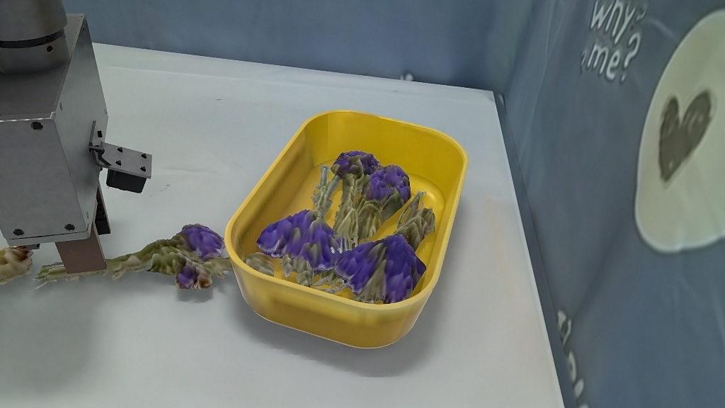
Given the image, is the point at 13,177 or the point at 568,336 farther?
the point at 568,336

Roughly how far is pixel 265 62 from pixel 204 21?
9.4 centimetres

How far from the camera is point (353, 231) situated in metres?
0.476

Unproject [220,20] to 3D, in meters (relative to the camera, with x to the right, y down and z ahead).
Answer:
(-0.183, -0.236, 0.715)

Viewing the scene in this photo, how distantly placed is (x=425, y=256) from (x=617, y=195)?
6.64 inches

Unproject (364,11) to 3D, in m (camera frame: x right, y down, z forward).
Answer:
(0.002, -0.237, 0.685)

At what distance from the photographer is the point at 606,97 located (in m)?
0.417

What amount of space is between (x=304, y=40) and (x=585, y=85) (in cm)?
39.7

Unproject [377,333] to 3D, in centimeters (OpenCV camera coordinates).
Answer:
(1.0, 9.2, 39.2)

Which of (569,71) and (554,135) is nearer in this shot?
(569,71)

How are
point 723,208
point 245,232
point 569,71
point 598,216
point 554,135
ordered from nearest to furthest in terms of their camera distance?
point 723,208 → point 598,216 → point 245,232 → point 569,71 → point 554,135

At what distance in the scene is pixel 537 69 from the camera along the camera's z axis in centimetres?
61.2

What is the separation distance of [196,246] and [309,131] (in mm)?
161

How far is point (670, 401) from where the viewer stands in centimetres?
30.2

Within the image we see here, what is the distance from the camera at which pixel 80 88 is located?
1.141 feet

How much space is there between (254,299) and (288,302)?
0.104ft

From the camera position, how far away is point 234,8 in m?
0.699

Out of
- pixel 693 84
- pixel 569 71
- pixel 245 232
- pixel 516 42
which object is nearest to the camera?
pixel 693 84

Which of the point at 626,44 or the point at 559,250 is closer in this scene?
the point at 626,44

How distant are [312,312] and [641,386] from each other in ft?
0.695

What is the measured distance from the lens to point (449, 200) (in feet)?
1.716

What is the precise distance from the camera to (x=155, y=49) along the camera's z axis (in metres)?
0.766

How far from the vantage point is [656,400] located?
313 mm
